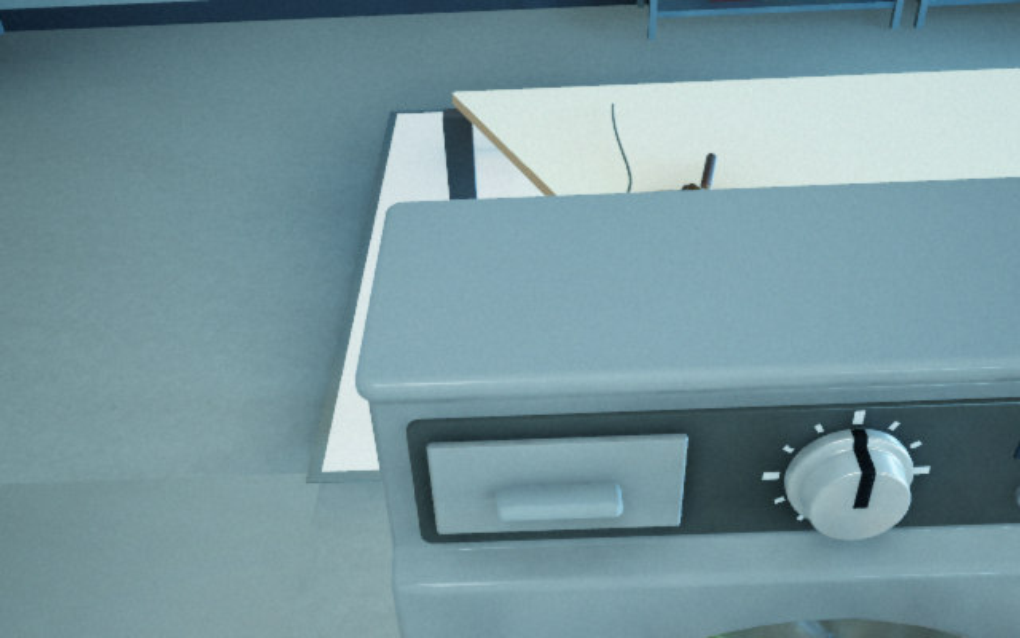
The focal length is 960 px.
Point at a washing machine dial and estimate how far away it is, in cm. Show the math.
Pixel: (827, 469)
Edge pixels: (784, 484), (910, 484)
Apparent size = 910 - 784 = 126 px
Real size ≈ 4.7 cm
Depth = focal length · real size / apparent size = 960 · 4.7 / 126 = 35.8 cm
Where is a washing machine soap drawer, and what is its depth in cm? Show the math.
Pixel: (517, 474)
Edge pixels: (432, 488), (683, 479)
Apparent size = √((683 - 432)² + (488 - 479)²) = 251 px
Real size ≈ 10.1 cm
Depth = focal length · real size / apparent size = 960 · 10.1 / 251 = 38.6 cm
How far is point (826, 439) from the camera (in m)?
0.375
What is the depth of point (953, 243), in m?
0.424
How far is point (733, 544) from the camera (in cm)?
41.6
